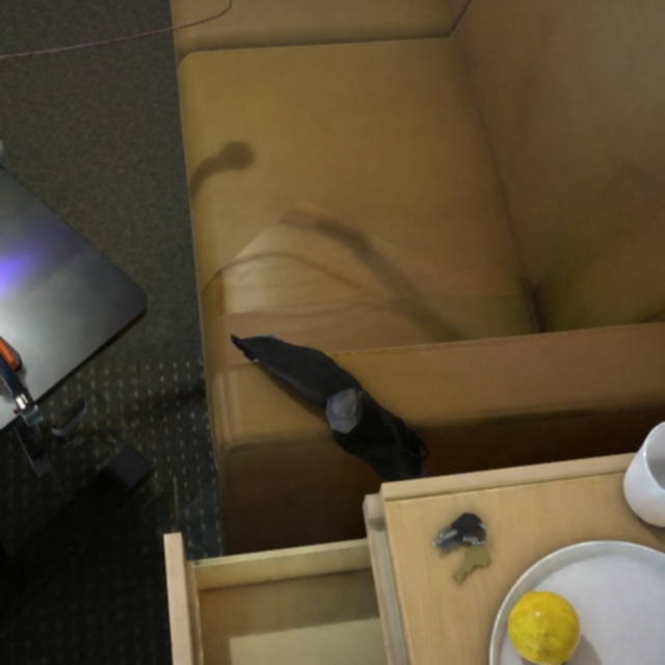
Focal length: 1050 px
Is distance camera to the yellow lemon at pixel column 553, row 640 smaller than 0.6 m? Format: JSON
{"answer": false}
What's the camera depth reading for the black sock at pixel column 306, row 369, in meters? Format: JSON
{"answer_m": 1.2}
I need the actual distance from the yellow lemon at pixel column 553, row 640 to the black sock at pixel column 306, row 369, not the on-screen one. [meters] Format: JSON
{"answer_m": 0.4}
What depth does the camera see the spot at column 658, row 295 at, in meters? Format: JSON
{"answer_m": 1.3}
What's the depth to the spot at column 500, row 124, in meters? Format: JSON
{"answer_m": 1.7}
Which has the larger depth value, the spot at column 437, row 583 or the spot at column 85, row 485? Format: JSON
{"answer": "spot at column 85, row 485"}
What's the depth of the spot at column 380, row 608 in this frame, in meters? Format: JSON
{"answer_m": 1.1}
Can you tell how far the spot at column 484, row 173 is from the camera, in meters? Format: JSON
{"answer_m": 1.7}
